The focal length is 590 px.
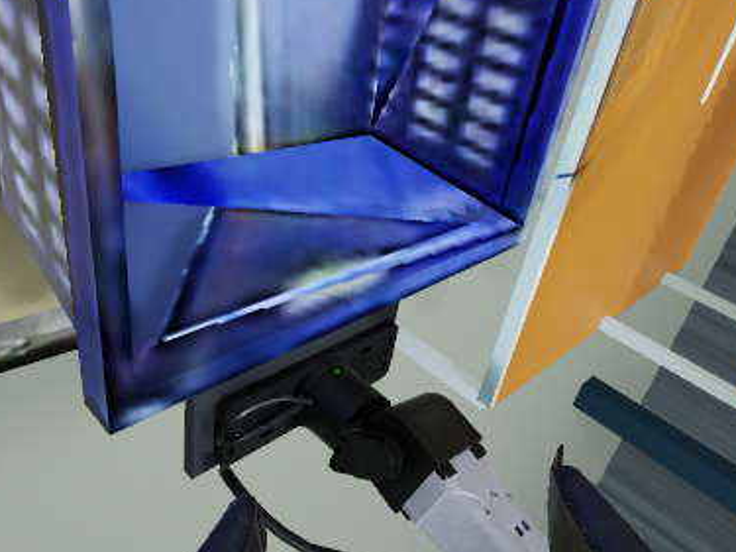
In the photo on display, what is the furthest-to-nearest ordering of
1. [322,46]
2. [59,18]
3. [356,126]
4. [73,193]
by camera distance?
[356,126] > [322,46] > [73,193] > [59,18]

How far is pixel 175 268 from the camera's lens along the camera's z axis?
0.914ft

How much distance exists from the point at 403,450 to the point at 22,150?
31.5cm

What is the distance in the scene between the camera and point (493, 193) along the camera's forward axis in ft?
1.302

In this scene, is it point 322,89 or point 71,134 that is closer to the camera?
point 71,134

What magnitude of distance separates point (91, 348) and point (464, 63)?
0.931ft

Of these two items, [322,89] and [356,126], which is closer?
[322,89]

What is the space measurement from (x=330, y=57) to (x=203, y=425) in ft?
0.941

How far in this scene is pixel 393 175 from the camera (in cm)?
40.7

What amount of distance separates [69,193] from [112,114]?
3.1cm

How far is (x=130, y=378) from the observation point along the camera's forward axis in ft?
0.702

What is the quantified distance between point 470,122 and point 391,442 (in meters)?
0.236

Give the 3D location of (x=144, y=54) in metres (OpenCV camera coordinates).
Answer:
(-0.113, -0.113, 0.307)

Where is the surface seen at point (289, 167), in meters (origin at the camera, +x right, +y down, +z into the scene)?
(-0.049, -0.069, 0.381)

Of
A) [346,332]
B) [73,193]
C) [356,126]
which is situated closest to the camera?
[73,193]

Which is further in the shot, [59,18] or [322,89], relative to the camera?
[322,89]

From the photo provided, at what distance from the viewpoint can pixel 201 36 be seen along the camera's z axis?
32.3 cm

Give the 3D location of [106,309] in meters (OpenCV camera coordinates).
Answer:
(-0.081, 0.010, 0.193)

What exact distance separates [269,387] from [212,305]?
0.235 meters

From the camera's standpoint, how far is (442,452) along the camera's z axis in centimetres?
43.5

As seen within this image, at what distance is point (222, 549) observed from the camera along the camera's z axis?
84mm

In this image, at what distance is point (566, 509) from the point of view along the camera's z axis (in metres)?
0.085

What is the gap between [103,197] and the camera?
174mm
